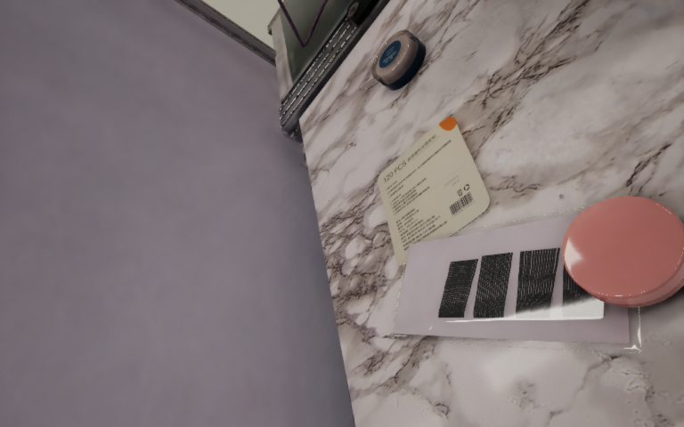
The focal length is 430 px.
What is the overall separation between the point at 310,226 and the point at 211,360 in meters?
0.269

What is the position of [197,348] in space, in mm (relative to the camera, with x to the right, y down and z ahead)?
(-117, 109, 351)

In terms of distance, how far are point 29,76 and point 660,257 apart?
0.549 meters

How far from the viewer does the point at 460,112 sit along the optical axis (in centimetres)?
39.6

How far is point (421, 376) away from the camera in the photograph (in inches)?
12.27

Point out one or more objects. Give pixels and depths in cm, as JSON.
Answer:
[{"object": "pink round compact", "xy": [634, 238], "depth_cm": 21.8}, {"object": "round pot", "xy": [386, 69], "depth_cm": 48.6}, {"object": "pale yellow packet", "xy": [410, 193], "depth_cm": 39.5}]

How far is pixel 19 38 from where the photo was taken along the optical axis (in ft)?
1.554

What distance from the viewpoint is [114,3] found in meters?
0.690

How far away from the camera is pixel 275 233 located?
1.734ft

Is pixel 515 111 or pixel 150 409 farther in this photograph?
pixel 515 111

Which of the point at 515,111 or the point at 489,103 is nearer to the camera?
the point at 515,111

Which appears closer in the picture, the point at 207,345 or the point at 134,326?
the point at 134,326

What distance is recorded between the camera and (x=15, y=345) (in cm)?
26.8

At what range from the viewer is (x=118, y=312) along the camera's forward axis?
327mm

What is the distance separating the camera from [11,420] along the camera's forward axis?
241 mm

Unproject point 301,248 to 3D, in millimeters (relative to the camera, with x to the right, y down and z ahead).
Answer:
(-51, 44, 542)

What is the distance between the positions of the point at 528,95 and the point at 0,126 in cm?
44.2

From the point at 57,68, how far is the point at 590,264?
54.7cm
